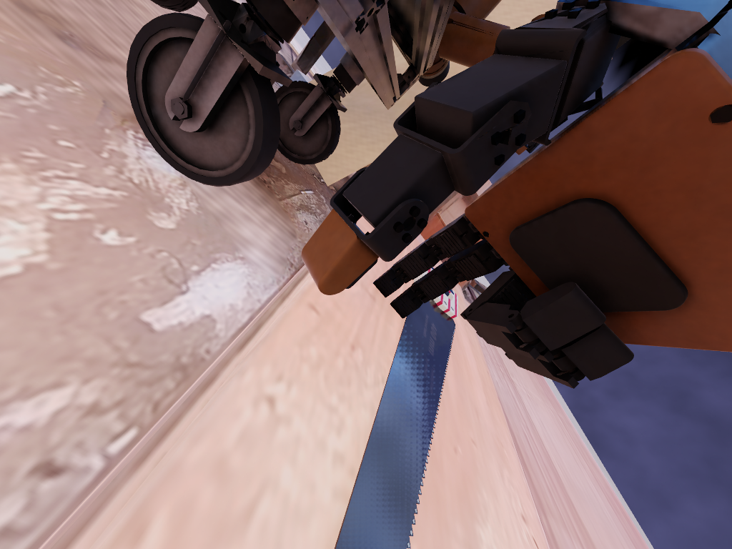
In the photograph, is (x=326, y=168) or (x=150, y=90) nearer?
(x=150, y=90)

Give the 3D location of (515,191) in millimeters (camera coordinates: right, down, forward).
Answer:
(84, -47, 143)

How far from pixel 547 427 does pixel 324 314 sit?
686 mm

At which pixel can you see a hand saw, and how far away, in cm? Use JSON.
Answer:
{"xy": [391, 510], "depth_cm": 13.8}

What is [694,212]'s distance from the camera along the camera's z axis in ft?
0.309

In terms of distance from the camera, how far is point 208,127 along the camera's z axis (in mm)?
304

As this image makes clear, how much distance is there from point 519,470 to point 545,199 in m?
0.385

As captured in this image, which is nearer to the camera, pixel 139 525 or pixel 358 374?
pixel 139 525

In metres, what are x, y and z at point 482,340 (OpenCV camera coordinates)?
(0.318, 0.180, 0.690)

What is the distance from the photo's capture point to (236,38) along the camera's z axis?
243mm

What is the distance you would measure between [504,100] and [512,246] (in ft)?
0.336

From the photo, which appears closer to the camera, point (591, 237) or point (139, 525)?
point (139, 525)

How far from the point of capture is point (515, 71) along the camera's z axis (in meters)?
0.094

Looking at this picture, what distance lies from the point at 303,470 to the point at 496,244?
0.588 feet

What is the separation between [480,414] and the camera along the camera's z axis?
0.342 meters

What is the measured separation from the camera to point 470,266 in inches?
9.18

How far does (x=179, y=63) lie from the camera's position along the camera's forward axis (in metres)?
0.278

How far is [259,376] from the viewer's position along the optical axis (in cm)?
13.1
